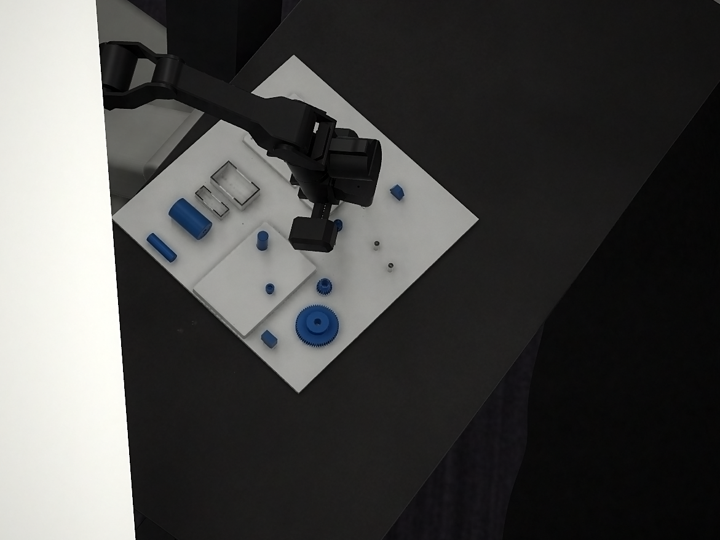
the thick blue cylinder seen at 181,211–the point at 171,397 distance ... 0.9 ft
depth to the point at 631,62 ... 10.9 ft
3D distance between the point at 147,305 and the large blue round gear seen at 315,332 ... 0.8 ft
